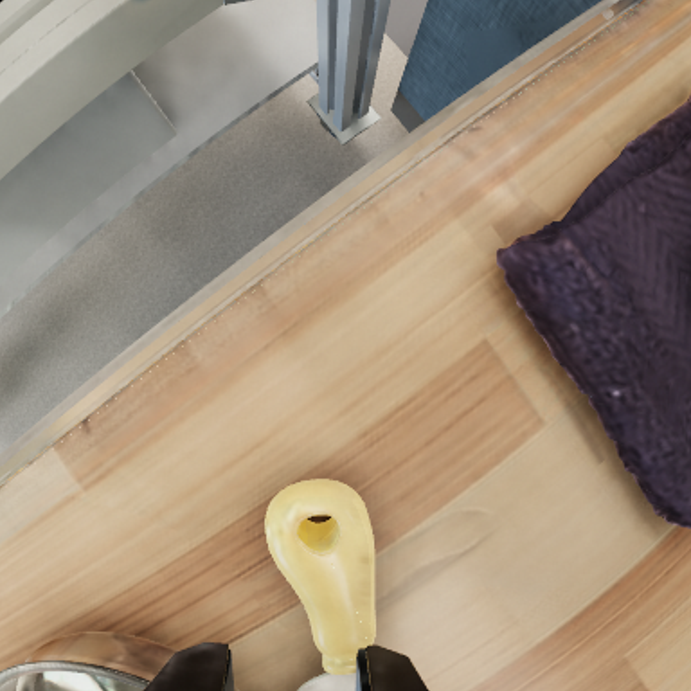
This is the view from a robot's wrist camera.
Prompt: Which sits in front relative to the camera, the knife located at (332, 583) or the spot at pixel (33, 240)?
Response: The knife located at (332, 583) is closer.

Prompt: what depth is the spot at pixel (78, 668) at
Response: 11.5 cm or so.

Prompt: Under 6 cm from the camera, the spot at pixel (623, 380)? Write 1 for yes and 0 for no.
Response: 0

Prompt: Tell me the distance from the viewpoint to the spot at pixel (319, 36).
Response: Estimated at 40.3 cm.

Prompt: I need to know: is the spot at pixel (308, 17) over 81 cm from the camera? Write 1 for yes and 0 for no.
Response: 0

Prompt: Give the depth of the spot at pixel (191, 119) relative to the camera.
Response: 45.5 cm from the camera.

